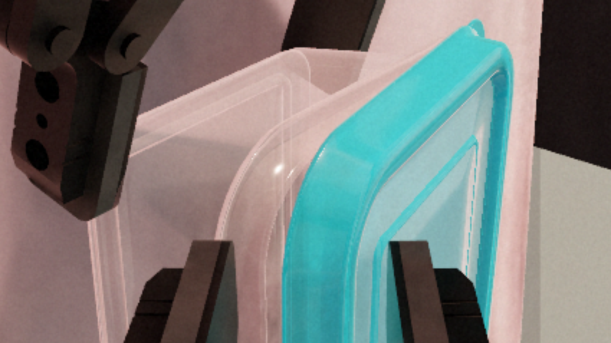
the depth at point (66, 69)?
approximately 18.3 cm

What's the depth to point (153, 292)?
approximately 16.7 cm

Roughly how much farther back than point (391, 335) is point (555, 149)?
approximately 40.9 cm

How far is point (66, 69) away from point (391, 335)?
approximately 7.4 cm

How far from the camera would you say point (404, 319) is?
approximately 15.1 cm

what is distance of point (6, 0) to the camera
approximately 16.1 cm

